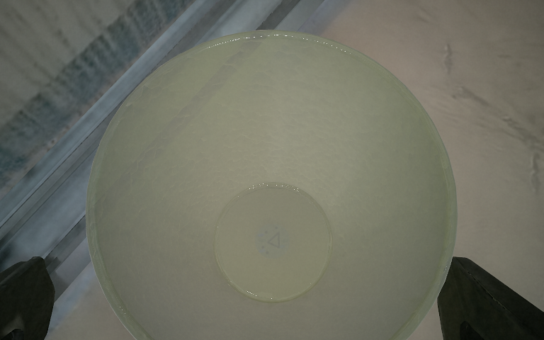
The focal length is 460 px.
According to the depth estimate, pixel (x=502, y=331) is 8 centimeters from the camera.
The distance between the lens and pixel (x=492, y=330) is 8 centimeters.
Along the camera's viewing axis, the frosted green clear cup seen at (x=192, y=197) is 16 centimeters out.
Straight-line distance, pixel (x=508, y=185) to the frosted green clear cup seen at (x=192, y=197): 13 centimeters.
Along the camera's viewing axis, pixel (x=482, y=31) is 22 centimeters out.
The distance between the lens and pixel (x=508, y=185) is 20 centimeters.
